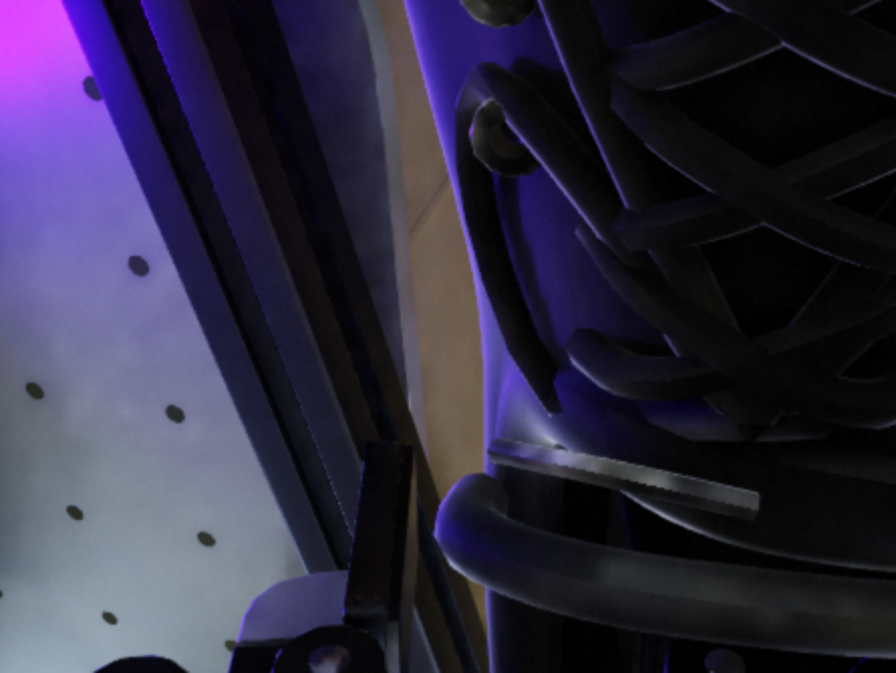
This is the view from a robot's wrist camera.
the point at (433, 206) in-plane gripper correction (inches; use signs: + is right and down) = -0.6, -0.6
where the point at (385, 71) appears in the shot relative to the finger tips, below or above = above
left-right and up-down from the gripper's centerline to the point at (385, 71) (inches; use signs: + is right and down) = -0.9, -1.7
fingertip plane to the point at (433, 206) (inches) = 2.8
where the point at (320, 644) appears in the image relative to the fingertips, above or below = below
